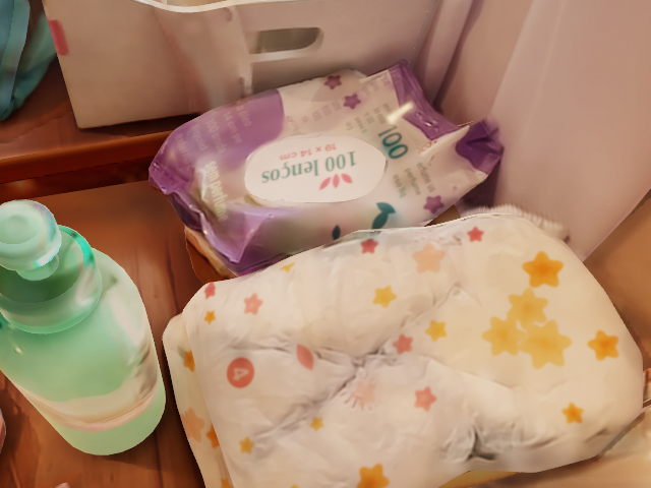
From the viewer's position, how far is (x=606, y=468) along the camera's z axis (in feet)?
0.855

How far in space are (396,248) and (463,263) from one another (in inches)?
1.37

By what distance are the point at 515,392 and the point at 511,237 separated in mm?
78

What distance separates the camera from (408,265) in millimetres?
295

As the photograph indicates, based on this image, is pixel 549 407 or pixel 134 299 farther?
pixel 549 407

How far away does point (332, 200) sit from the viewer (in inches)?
13.65

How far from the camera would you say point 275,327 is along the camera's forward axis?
0.905ft

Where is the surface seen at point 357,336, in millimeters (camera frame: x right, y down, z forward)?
(15, 43, 278)

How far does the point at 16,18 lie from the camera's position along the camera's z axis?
0.366 metres

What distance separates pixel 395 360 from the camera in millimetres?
278

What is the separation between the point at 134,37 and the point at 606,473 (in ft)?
1.088

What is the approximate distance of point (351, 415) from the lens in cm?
26.3

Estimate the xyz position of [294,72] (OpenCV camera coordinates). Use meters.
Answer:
(-0.021, -0.117, 0.406)

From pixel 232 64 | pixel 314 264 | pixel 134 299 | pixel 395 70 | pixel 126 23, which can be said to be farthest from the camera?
pixel 395 70

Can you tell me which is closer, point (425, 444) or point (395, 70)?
point (425, 444)

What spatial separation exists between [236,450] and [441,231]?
148mm

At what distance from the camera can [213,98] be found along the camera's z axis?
0.403 meters

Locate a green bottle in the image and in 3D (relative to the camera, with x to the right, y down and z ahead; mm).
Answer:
[92, 390], at (-89, 56, 225)
